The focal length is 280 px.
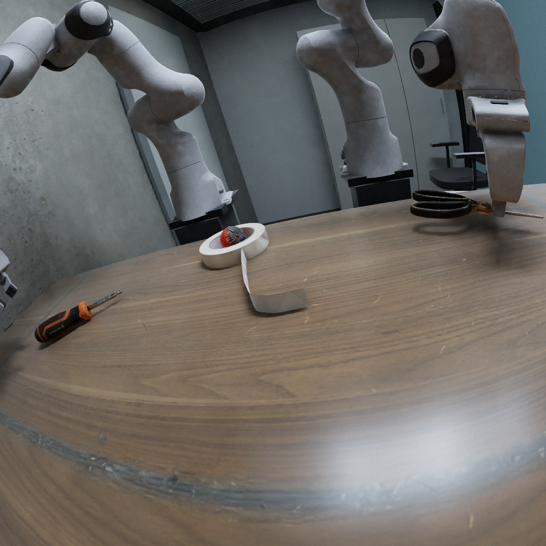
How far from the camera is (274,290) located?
13.02 inches

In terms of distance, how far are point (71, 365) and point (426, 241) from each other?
513 mm

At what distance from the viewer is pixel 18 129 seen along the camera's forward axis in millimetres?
561

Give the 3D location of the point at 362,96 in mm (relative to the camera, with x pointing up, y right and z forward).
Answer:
(404, 204, 521)

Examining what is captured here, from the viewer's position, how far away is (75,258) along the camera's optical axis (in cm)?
82.1

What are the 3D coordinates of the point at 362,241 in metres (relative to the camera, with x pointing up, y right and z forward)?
(0.044, 0.126, 0.374)

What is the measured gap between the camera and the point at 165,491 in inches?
5.56

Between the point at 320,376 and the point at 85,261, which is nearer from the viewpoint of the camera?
the point at 320,376

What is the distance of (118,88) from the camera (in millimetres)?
1073

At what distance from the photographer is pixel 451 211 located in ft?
1.021

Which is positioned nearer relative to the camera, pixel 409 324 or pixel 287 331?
pixel 409 324

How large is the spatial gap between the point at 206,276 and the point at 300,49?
1.764ft

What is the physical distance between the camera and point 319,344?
9.24 inches

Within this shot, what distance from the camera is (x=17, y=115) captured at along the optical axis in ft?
1.782

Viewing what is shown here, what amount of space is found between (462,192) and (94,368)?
671 mm

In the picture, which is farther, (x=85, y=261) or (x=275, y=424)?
(x=85, y=261)

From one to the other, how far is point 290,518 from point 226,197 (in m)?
0.794

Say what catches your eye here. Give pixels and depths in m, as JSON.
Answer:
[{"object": "white tape", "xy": [266, 303], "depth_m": 0.290}]
